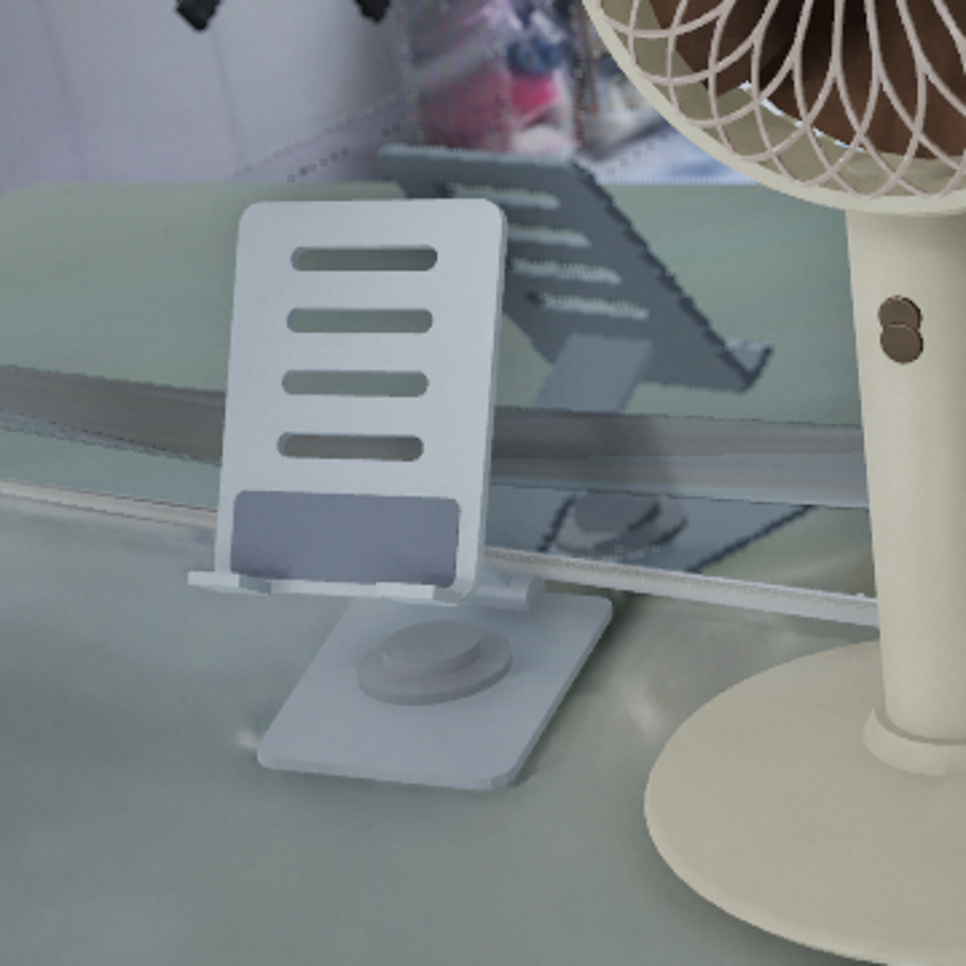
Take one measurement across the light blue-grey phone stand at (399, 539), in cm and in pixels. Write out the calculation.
Physical size ≈ 13.3 cm
Edges: (399, 201), (399, 780)
Size in pixels = 780 - 201 = 579 px
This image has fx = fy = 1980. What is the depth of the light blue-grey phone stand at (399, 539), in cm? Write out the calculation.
Depth = focal length × physical size / size in pixels = 1980 × 13.3 / 579 = 45.5 cm
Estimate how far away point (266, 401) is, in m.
0.469
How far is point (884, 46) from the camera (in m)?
0.349
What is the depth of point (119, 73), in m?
0.531
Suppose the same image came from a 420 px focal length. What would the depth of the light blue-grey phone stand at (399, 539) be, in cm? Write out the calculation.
Depth = focal length × physical size / size in pixels = 420 × 13.3 / 579 = 9.6 cm
